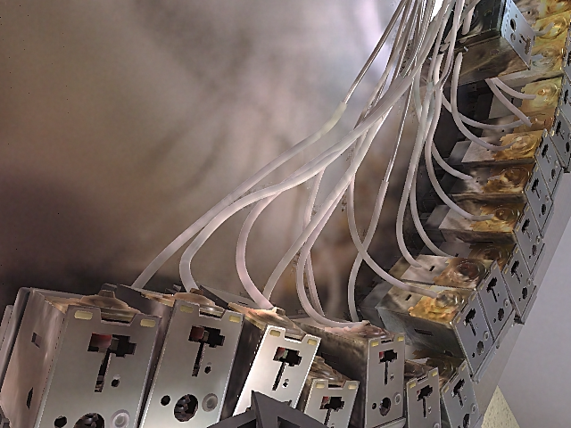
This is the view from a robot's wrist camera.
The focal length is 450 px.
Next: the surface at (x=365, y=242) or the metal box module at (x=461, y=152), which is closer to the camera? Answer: surface at (x=365, y=242)
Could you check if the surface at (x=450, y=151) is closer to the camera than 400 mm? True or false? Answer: true
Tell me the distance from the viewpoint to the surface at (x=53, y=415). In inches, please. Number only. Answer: 3.7
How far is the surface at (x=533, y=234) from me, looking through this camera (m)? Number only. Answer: 0.243
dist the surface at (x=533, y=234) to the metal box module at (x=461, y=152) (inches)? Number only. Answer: 2.7
